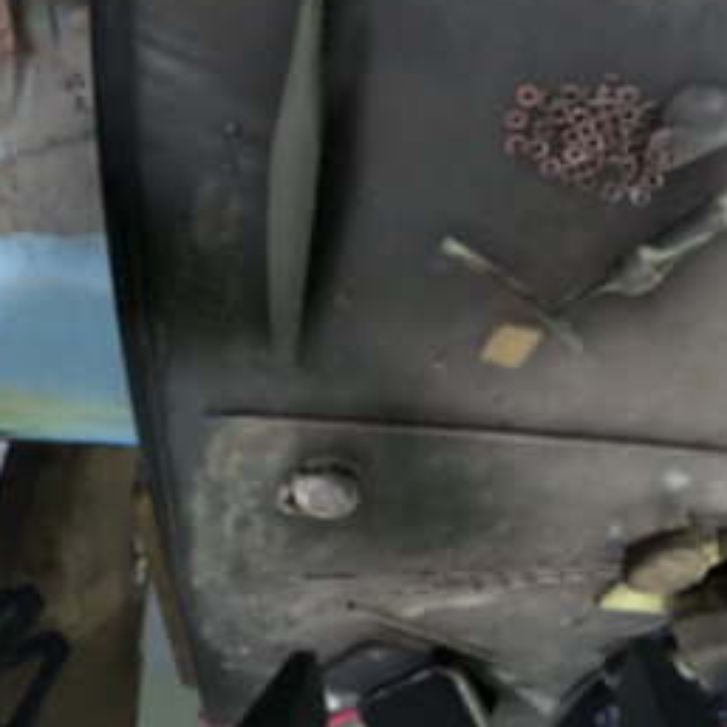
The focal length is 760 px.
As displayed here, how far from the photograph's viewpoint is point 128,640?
0.581 metres

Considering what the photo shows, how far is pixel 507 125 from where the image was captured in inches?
5.93

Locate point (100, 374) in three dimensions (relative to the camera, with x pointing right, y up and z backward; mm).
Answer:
(-97, -1, -273)

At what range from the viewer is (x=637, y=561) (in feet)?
0.777

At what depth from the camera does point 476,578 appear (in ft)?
0.941

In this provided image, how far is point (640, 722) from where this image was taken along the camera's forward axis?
8.0 cm

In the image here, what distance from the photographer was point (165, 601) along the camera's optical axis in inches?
13.97

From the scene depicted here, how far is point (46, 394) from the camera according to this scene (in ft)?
0.874

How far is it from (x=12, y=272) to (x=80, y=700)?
1.322ft

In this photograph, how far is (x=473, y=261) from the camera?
0.173 metres

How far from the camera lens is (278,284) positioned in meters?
0.175

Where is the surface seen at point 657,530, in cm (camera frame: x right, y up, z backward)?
(10.0, -5.5, -24.1)

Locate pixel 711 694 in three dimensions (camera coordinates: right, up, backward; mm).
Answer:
(172, -160, -324)

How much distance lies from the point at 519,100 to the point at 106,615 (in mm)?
575
